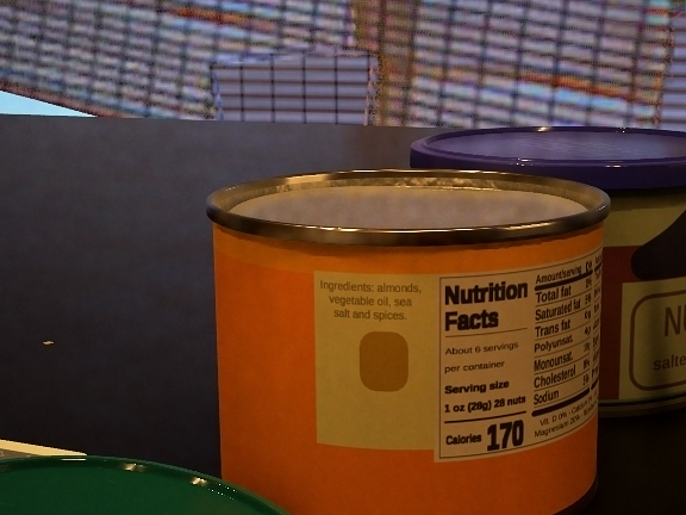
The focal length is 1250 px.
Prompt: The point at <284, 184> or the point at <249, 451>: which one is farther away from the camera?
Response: point at <284, 184>

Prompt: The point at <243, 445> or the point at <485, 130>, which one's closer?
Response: point at <243, 445>

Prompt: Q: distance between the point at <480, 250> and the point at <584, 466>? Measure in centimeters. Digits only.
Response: 5.7

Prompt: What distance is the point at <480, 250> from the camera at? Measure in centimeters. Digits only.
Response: 22.5

